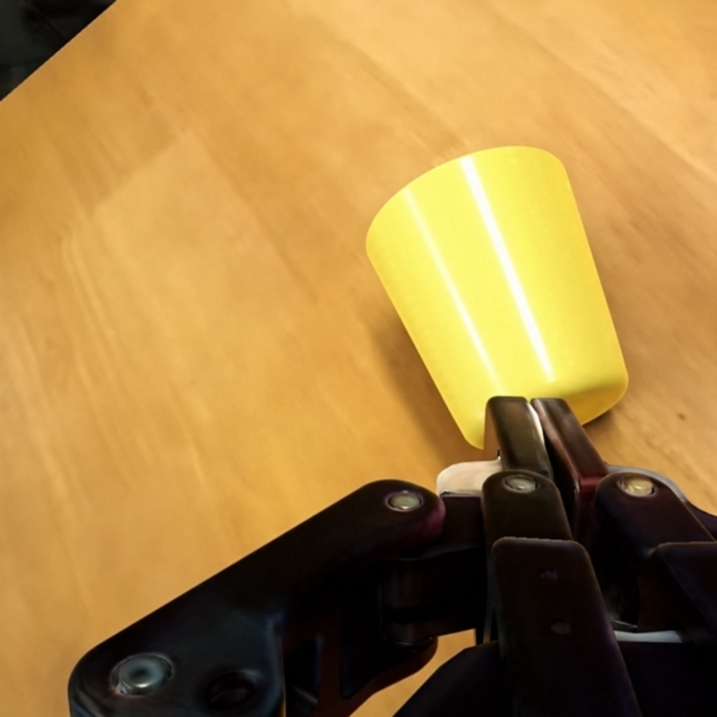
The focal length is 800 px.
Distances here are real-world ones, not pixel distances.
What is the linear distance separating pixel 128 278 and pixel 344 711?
337 millimetres

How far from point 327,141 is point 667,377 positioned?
0.202m

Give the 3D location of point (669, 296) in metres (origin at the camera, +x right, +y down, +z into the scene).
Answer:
(0.114, -0.023, 0.294)

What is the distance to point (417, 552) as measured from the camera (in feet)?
0.378

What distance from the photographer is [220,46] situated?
458 mm

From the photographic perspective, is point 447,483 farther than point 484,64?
No

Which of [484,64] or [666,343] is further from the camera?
[484,64]

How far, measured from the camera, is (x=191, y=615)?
0.092m

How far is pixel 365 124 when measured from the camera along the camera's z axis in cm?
38.8

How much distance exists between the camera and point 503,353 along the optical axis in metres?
0.246

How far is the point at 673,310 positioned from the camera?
0.292 m

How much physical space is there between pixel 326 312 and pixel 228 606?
0.869ft

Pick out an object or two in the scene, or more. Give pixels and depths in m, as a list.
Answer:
- yellow cup (470,227): 0.255 m

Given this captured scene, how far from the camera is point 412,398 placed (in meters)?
0.321

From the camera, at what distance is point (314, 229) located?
37.6 centimetres

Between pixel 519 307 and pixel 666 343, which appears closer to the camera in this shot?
pixel 519 307

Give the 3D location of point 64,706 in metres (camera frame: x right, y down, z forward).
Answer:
(-0.121, 0.143, 0.331)

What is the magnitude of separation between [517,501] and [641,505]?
0.018 metres
